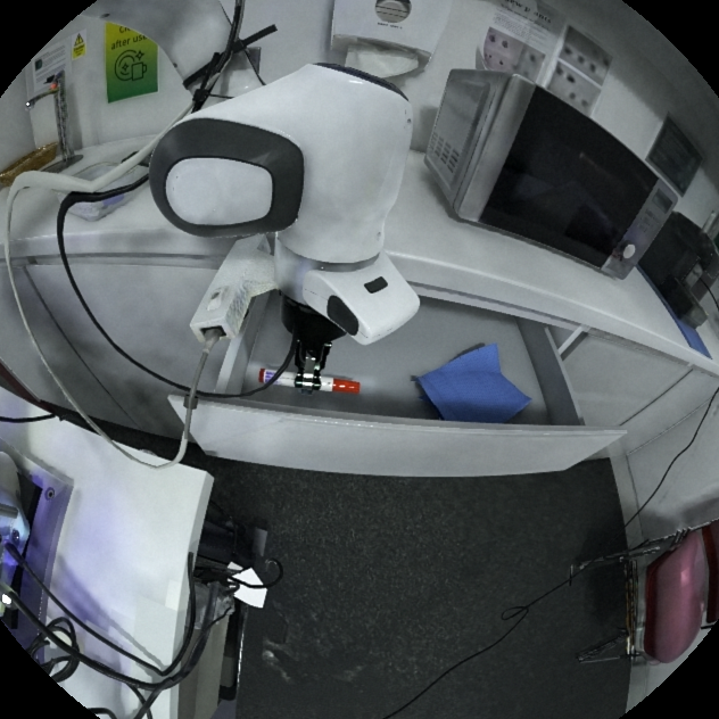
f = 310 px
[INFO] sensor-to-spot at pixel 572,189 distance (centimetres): 35.2
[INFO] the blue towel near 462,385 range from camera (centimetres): 47.7
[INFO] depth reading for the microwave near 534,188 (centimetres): 36.3
